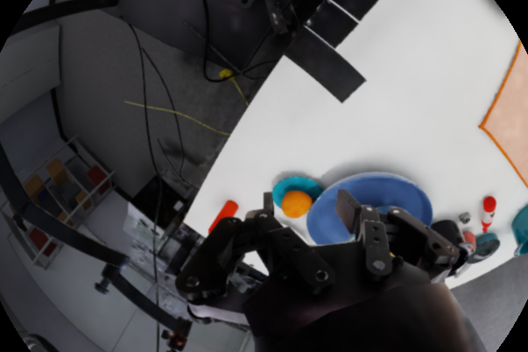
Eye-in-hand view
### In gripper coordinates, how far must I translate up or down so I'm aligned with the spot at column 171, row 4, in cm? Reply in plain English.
The TCP, moving up or down in the gripper frame to center on the spot at column 171, row 4, needs to go 29.3 cm up.

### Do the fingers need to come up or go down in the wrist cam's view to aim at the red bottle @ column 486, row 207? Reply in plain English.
That's a move down.

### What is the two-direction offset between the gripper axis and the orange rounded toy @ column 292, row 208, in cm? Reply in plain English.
To center the orange rounded toy @ column 292, row 208 on the tool axis, the gripper moves 1.5 cm to the right and 9.5 cm down.

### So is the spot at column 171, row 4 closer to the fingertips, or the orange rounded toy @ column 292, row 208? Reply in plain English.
The orange rounded toy @ column 292, row 208 sits closer.

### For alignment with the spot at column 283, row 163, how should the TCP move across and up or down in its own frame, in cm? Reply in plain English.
Aligning the claw with the spot at column 283, row 163 in the end effector's frame takes 0.2 cm to the left and 2.3 cm down.

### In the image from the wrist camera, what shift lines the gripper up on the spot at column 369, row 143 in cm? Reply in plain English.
12.5 cm to the right and 2.9 cm up, then it's aligned.

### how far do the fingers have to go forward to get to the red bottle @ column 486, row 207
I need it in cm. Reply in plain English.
2.9 cm along the approach axis.

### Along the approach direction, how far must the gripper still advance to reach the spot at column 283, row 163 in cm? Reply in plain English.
Roughly 18.8 cm.

